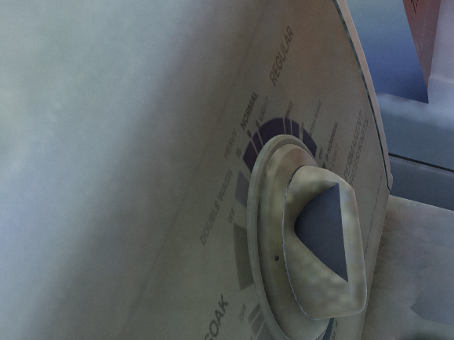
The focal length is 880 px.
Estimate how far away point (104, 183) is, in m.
0.21
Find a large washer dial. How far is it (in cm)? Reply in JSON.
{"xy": [307, 233], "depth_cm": 29.0}
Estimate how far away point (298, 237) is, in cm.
28.9
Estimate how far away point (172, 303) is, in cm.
22.9
